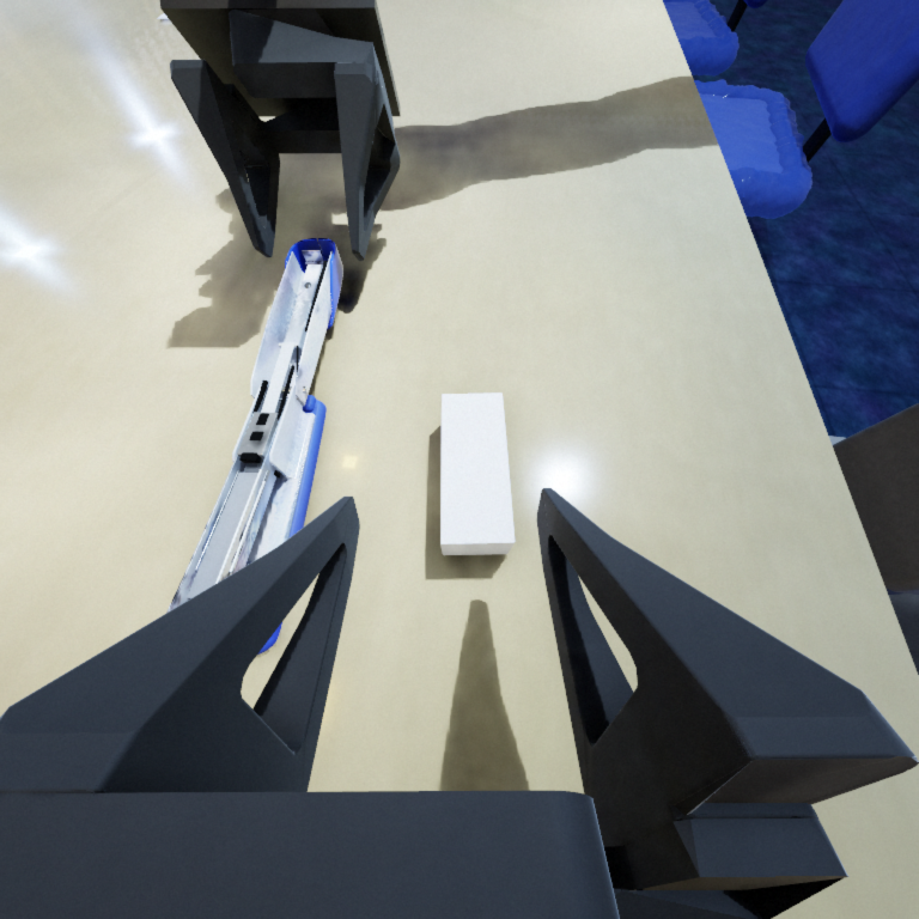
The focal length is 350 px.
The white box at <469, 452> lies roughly 49 millimeters from the fingertips.
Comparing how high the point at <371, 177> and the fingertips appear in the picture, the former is higher.
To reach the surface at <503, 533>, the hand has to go right.
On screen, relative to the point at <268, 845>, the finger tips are higher.
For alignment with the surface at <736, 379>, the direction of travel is right.
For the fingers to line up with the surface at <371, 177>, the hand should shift 51 millimeters left.
